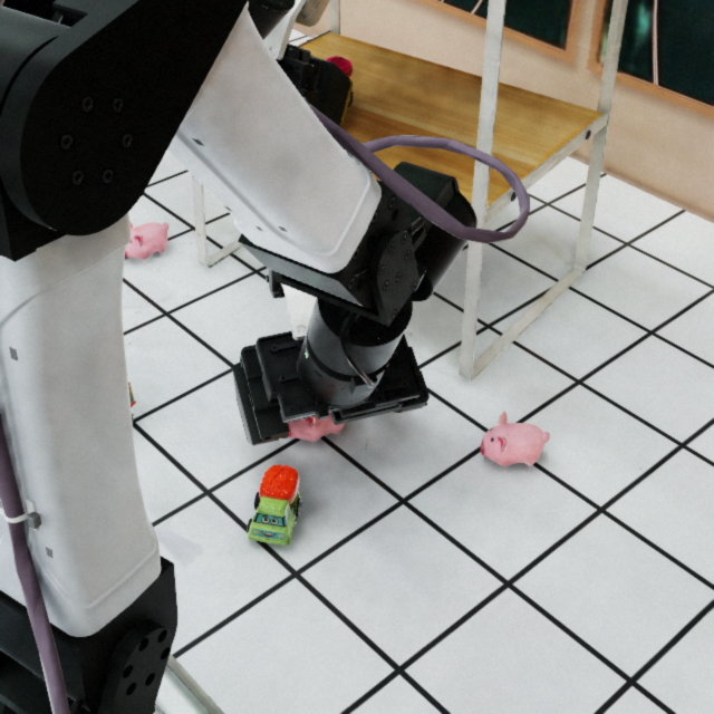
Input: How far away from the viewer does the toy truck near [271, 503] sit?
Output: ~0.708 metres
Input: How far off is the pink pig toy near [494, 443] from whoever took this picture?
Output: ~0.771 metres
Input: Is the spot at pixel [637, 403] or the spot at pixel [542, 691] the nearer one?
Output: The spot at pixel [542, 691]
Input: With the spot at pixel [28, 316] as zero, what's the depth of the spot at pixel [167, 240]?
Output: ~0.654 metres
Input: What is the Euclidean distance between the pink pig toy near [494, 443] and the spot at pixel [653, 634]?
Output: ~0.177 metres
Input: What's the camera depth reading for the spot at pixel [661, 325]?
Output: ~0.919 metres
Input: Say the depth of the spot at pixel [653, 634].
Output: ~0.666 metres
